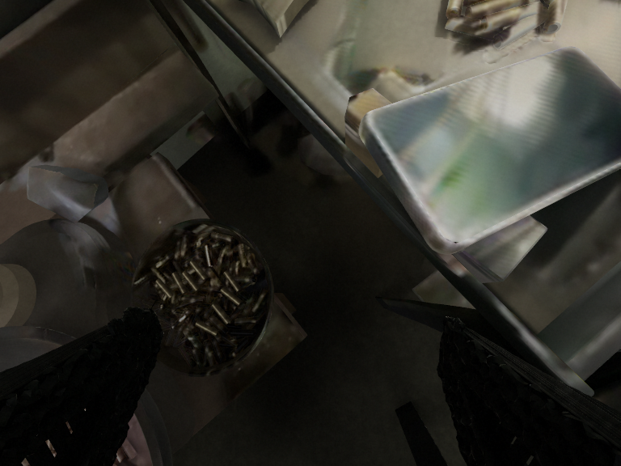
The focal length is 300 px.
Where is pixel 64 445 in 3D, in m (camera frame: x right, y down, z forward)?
(-0.055, 0.048, 0.068)

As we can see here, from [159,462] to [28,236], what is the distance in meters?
0.388

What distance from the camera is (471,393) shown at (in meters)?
0.082

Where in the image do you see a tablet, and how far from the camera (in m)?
[480, 129], 0.137 m

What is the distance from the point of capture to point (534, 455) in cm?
5.9

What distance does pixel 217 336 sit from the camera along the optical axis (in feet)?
1.268

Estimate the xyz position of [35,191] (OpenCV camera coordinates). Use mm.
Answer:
(-390, -59, 430)

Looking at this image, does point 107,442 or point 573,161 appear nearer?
point 107,442

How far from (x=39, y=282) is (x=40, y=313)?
4.4 centimetres

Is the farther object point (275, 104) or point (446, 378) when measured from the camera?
point (275, 104)

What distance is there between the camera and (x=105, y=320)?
41.1 cm

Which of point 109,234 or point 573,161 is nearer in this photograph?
point 573,161

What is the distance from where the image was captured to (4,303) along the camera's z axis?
1.327 feet

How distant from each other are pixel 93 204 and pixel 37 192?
2.69 inches

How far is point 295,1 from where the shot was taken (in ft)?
0.613

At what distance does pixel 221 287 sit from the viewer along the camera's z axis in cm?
40.4

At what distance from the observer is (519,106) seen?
0.477ft

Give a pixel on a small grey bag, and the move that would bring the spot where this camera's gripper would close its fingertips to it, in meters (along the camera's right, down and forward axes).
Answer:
(71, 196), offset (-0.334, -0.084, 0.328)

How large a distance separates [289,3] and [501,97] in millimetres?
135
